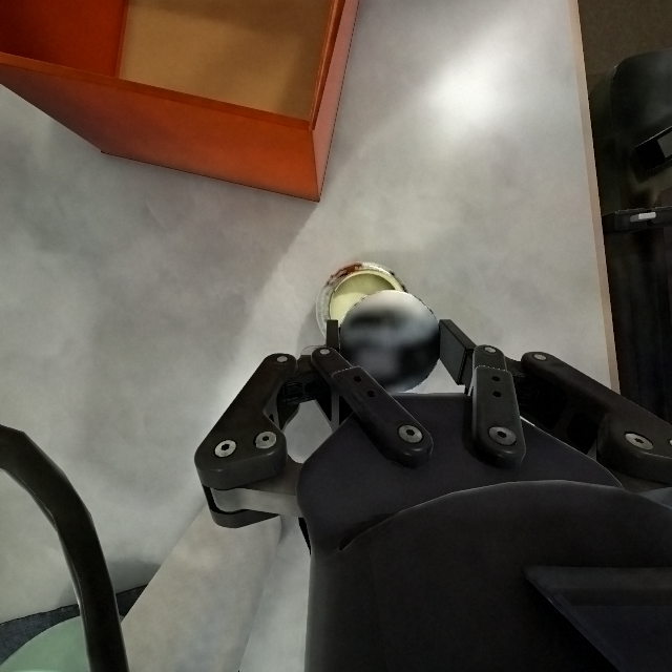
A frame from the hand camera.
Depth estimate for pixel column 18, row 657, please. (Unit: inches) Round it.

About 8 inches.

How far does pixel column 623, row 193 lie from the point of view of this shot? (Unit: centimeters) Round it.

Its depth is about 28 centimeters.

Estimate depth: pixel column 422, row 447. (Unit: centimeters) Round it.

Estimated at 7 centimeters.

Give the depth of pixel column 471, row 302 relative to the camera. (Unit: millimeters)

Its depth is about 261 millimeters.

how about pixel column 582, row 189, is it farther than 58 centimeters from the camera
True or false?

false

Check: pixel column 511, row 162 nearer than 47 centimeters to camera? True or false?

true

